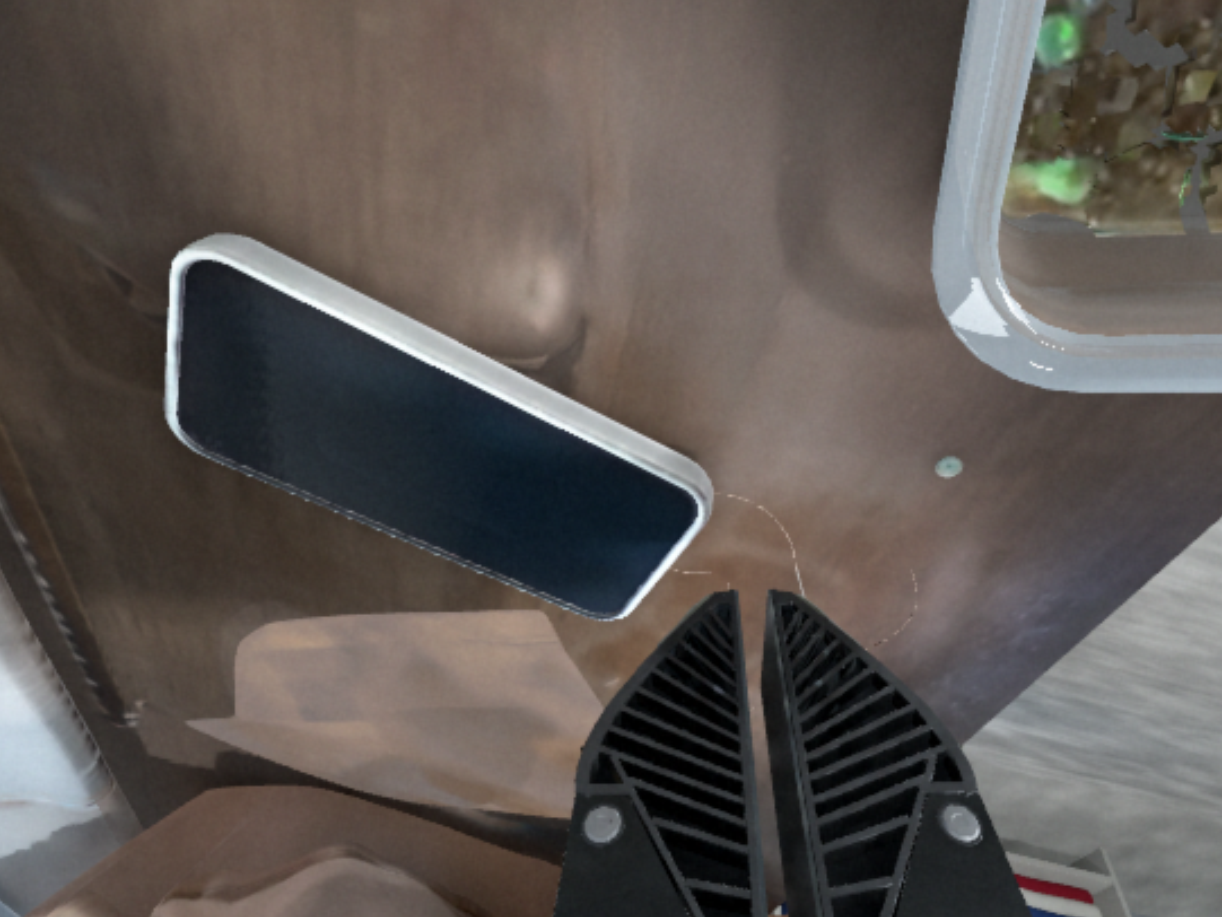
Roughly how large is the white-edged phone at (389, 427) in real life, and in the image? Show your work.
True size ~ 15.9 cm
Opposite edges: (169, 318), (668, 567)
Size in the image = sqrt((668 - 169)**2 + (567 - 318)**2) = 558 px
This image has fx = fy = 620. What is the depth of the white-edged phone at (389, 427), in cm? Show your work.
Depth = focal length * true size / size in the image = 620 * 15.9 / 558 = 17.7 cm
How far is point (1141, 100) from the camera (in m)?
0.12
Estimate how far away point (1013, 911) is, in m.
0.07
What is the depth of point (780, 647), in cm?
10.6
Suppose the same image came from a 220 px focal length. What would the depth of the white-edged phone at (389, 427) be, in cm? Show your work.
Depth = focal length * true size / size in the image = 220 * 15.9 / 558 = 6.3 cm
